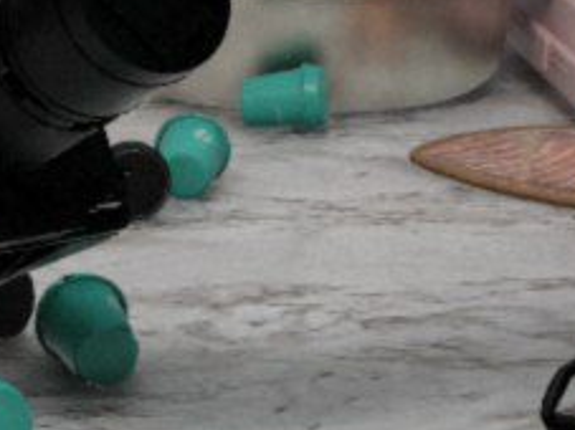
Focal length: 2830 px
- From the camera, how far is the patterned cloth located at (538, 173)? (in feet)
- about 4.5 feet
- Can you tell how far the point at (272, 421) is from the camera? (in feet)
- about 3.3 feet
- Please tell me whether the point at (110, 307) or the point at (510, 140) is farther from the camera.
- the point at (510, 140)
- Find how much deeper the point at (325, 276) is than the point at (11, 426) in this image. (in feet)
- about 0.9 feet
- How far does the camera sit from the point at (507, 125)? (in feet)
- about 4.9 feet
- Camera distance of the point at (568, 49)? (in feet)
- about 5.0 feet
